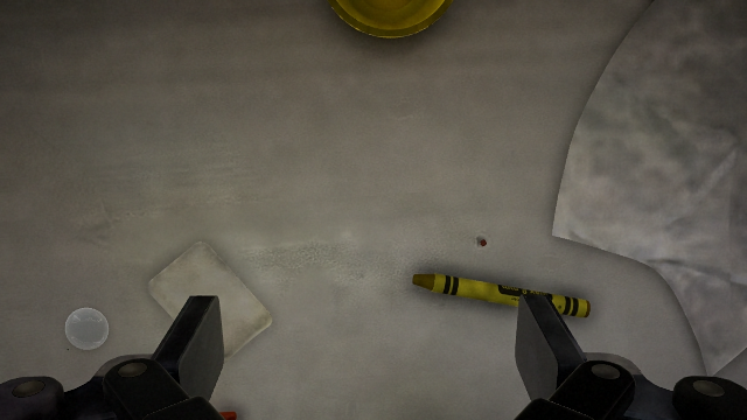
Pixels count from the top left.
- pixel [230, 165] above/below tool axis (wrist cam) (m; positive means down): -0.012
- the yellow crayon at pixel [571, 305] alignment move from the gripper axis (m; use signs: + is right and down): [0.097, 0.054]
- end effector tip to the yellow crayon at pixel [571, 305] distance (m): 0.157
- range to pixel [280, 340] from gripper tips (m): 0.143
